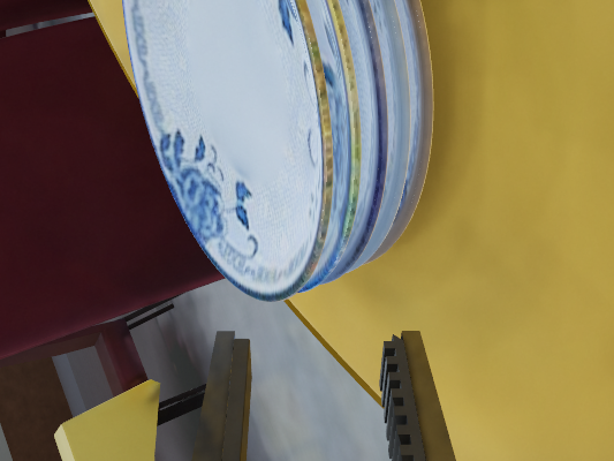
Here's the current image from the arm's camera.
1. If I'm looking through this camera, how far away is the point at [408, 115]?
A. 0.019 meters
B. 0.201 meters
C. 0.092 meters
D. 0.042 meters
B. 0.201 meters
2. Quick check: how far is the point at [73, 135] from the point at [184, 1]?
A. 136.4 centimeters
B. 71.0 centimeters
B. 71.0 centimeters
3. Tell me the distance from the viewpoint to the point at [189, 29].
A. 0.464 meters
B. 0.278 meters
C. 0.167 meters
B. 0.278 meters
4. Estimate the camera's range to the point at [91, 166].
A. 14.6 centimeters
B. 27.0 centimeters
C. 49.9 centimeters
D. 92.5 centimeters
D. 92.5 centimeters
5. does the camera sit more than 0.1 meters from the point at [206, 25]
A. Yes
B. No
A. Yes
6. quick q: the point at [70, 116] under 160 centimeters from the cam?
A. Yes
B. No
A. Yes
